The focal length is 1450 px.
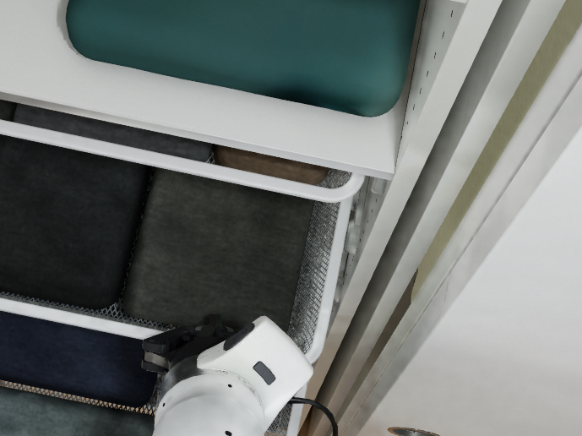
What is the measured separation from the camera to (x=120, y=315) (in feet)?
4.917

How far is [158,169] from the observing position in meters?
1.464

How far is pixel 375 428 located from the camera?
1.582 metres

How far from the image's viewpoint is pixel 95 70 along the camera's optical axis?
112.2 centimetres

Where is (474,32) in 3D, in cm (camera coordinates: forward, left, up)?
(85.3, -10.8, 10.9)

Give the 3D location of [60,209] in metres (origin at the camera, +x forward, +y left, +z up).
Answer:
(1.437, 0.229, 0.009)

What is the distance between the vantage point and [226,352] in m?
1.151

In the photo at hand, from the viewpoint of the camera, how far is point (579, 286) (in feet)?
3.100

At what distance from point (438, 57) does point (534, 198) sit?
0.536 ft

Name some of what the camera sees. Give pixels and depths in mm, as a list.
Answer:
- mesh drawer (332, 269): 1360 mm

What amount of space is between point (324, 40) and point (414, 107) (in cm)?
8.3

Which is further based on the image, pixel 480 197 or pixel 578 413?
pixel 578 413

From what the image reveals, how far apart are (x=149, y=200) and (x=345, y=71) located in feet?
1.449

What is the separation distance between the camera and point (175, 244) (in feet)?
4.712

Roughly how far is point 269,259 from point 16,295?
301 mm

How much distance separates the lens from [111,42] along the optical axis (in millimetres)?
1071

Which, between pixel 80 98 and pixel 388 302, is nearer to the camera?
pixel 80 98

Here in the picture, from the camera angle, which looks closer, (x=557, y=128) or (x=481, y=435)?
(x=557, y=128)
